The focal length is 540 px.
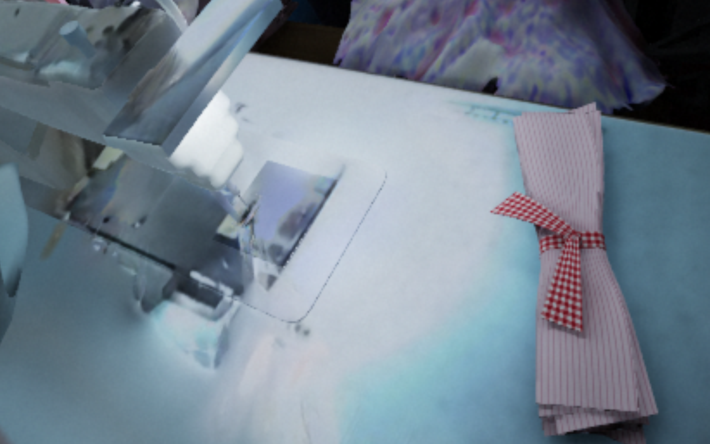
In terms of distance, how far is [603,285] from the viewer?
37.2 cm

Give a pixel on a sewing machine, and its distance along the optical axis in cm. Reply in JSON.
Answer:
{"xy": [38, 63], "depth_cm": 40.2}

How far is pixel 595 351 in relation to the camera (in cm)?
34.9

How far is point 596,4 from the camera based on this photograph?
682 millimetres

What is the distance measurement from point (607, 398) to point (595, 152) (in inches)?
7.74

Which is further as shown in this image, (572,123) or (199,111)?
(572,123)

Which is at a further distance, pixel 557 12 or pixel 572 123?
pixel 557 12

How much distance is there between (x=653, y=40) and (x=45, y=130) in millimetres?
1022

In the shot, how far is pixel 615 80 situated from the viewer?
2.235 feet

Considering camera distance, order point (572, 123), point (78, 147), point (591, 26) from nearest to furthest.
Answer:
point (572, 123), point (78, 147), point (591, 26)

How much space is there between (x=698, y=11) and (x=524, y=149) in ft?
3.154

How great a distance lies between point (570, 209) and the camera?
1.353ft

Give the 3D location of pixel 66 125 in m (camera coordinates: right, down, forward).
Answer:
(-0.230, -0.077, 0.441)

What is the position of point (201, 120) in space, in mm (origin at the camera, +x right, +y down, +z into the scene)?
(-122, -81, 437)

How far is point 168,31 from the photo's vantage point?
0.391 metres

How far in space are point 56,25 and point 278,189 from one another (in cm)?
23.0

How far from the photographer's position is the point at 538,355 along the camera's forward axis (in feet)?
1.177

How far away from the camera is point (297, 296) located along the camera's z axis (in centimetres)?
47.5
